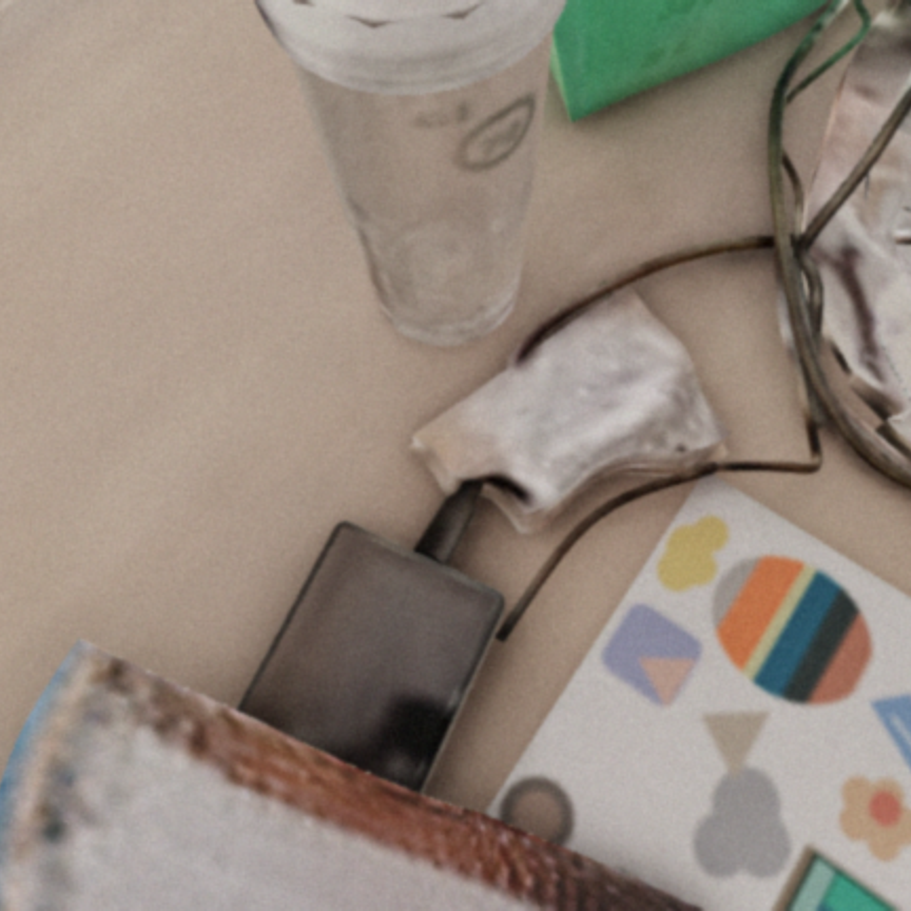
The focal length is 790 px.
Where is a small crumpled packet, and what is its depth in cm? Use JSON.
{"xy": [576, 412], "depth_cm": 33.8}
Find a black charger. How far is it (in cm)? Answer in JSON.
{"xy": [351, 640], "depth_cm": 30.3}
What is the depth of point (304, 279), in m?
0.392
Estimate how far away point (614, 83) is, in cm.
40.0
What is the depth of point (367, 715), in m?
0.293
